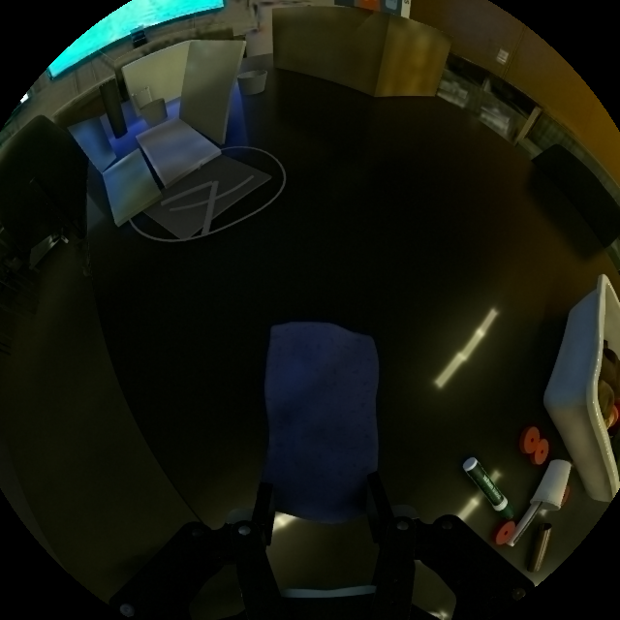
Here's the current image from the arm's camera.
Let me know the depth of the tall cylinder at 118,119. From the lens, the tall cylinder at 118,119 is about 38.7 cm away.
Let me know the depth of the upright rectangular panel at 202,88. From the lens, the upright rectangular panel at 202,88 is about 32.8 cm away.
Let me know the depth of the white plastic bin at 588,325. From the lens, the white plastic bin at 588,325 is about 18.9 cm away.
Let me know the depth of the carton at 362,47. From the lens, the carton at 362,47 is about 40.1 cm away.
